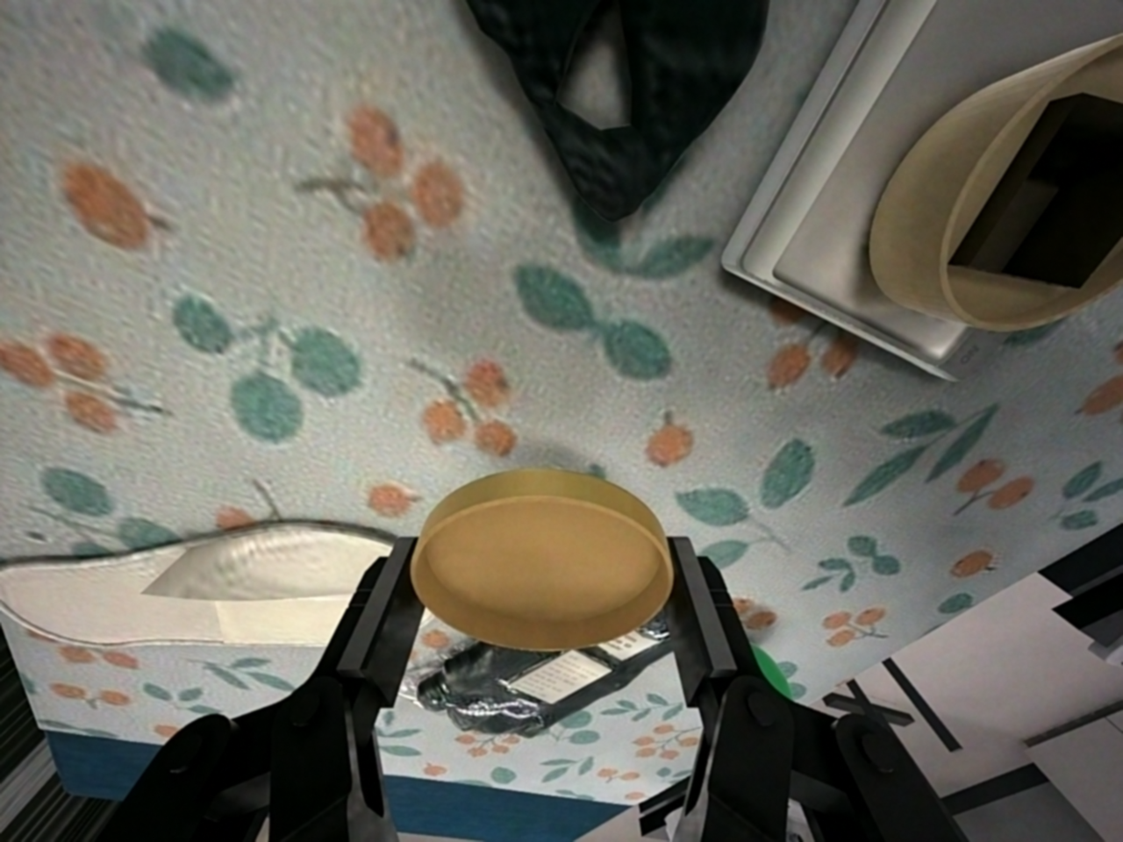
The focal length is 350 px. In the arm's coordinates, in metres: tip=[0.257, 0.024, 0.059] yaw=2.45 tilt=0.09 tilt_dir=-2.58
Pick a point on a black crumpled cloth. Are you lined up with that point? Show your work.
Black crumpled cloth: pixel (609, 171)
Spot straight below the gripper: (546, 437)
Error right in the image ≈ 0.021 m
Error up in the image ≈ 0.106 m
Image right, in the arm's axes = (cos(yaw), sin(yaw)) = (cos(2.45), sin(2.45)) = (-0.770, 0.638)
Image up, in the arm's axes = (-sin(yaw), cos(yaw)) = (-0.638, -0.770)
Move = error right × image right + error up × image up = 0.021 × (-0.770, 0.638) + 0.106 × (-0.638, -0.770) = (-0.084, -0.068) m
Goal = tip + move = (0.257, 0.024) + (-0.084, -0.068) = (0.173, -0.044) m
Length of the move = √((-0.084)² + (-0.068)²) = 0.108 m
Lined up (within 0.02 m)? 0.108 ≥ 0.02, so no
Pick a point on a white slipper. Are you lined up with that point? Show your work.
White slipper: pixel (276, 604)
Spot straight below the gripper: (546, 437)
Error right in the image ≈ -0.171 m
Error up in the image ≈ -0.115 m
Image right, in the arm's axes = (cos(yaw), sin(yaw)) = (cos(2.45), sin(2.45)) = (-0.770, 0.638)
Image up, in the arm's axes = (-sin(yaw), cos(yaw)) = (-0.638, -0.770)
Move = error right × image right + error up × image up = -0.171 × (-0.770, 0.638) + (-0.115) × (-0.638, -0.770) = (0.205, -0.021) m
Goal = tip + move = (0.257, 0.024) + (0.205, -0.021) = (0.462, 0.003) m
Length of the move = √(0.205² + (-0.021)²) = 0.206 m
Lined up (within 0.02 m)? 0.206 ≥ 0.02, so no
